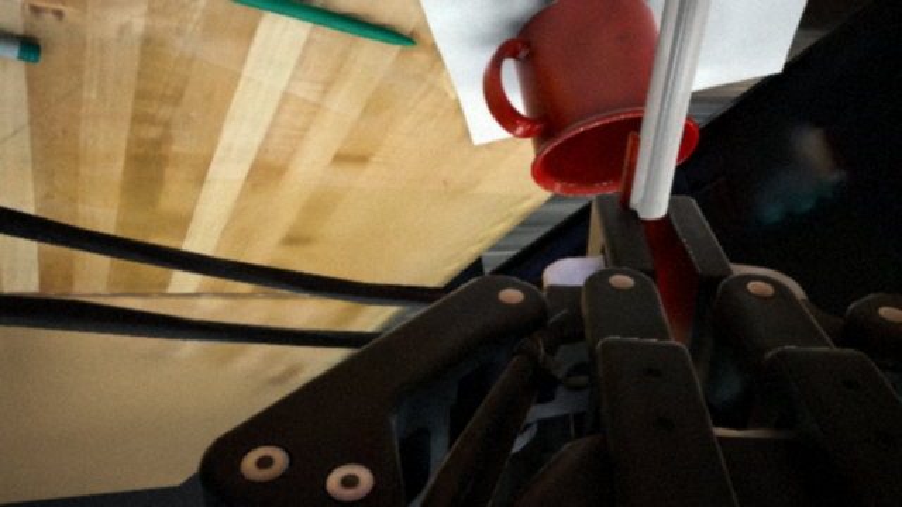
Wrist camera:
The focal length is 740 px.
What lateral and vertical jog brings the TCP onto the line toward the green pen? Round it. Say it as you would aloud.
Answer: left: five inches, up: zero inches
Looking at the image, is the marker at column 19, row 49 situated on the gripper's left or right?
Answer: left
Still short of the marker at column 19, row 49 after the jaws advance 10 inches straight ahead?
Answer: no
